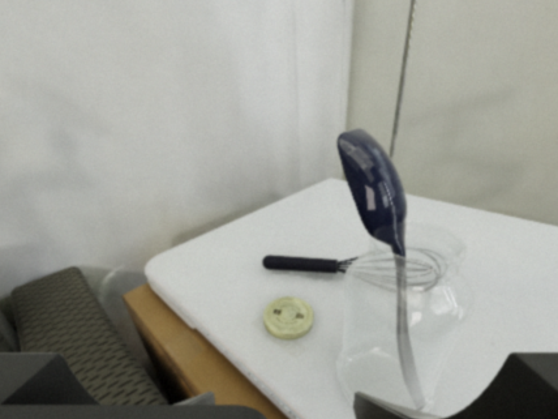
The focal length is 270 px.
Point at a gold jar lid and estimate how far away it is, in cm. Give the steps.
Location: (280, 321)
Opposite edges: (263, 318), (313, 318)
Span in pixels = 313 − 263 = 50 px
Actual span ≈ 6.3 cm
Depth = focal length × actual span ÷ span in pixels = 270 × 6.3 ÷ 50 = 34.0 cm
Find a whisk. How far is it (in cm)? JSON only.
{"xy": [283, 264], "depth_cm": 42.5}
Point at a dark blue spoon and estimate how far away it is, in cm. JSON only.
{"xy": [356, 155], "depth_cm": 17.5}
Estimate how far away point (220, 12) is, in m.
0.65
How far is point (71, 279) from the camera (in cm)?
53.0
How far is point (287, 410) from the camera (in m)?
0.26
